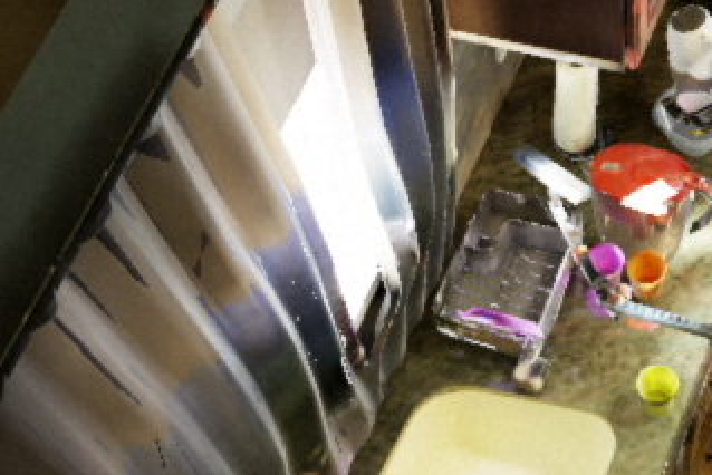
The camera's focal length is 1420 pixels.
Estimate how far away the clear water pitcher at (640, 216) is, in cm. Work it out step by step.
Physical span ≈ 22.9 cm
Endpoints: (593, 209), (704, 226)
Span in pixels = √((704 - 593)² + (226 - 209)²) = 112 px
Distance from the camera = focal length · physical span / span in pixels = 1420 · 22.9 / 112 = 290.3 cm
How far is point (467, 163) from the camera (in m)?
3.19
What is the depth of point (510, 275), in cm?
302.2
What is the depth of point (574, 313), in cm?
299.1
